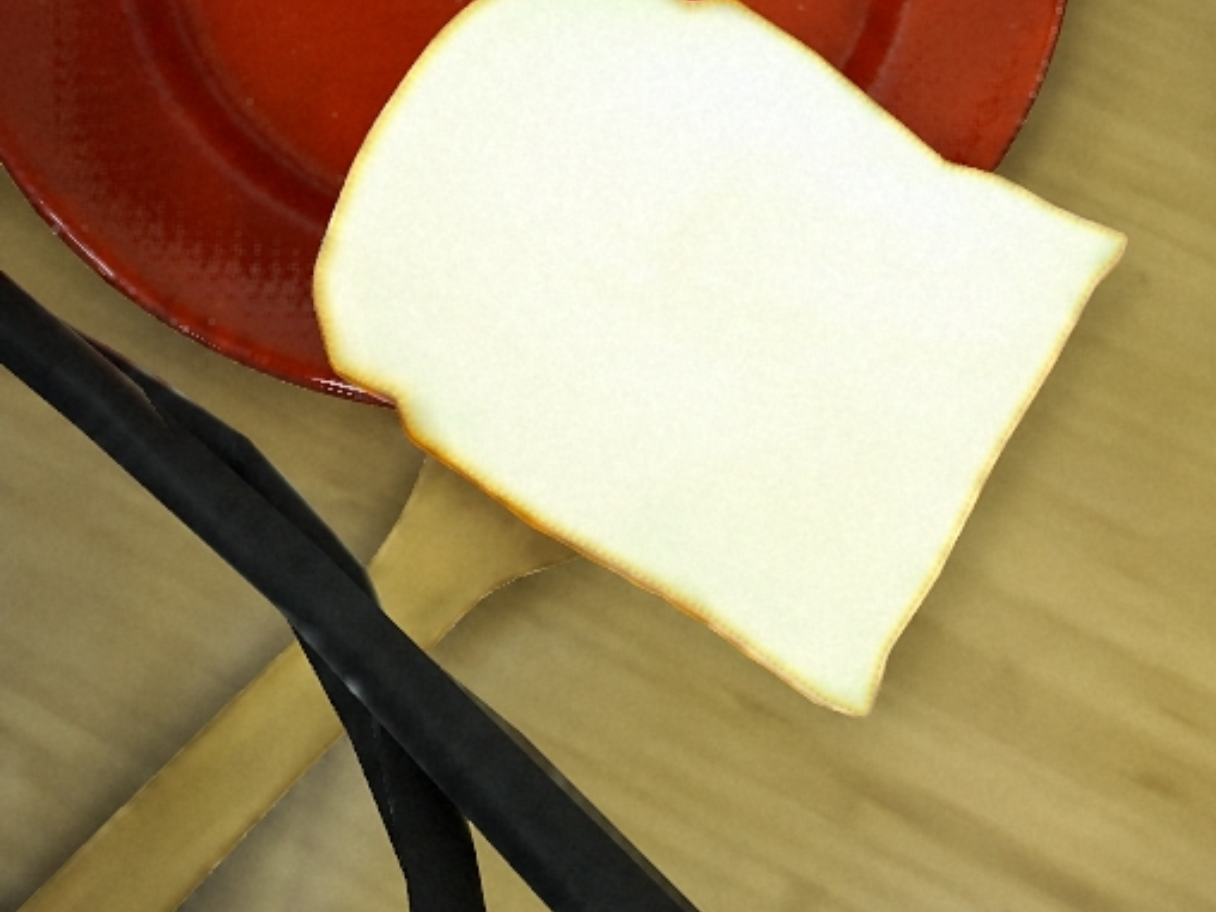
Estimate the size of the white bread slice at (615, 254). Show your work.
Physical span ≈ 13.1 cm
Edge pixels: (380, 113), (987, 478)
Apparent span = sqrt((987 - 380)^2 + (478 - 113)^2) = 708 px
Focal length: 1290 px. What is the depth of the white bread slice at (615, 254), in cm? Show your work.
Depth = focal length * physical span / apparent span = 1290 * 13.1 / 708 = 23.9 cm
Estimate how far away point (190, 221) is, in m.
0.271
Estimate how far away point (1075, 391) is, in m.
0.293
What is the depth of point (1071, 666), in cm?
27.6
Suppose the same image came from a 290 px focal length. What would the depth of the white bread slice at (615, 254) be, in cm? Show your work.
Depth = focal length * physical span / apparent span = 290 * 13.1 / 708 = 5.4 cm
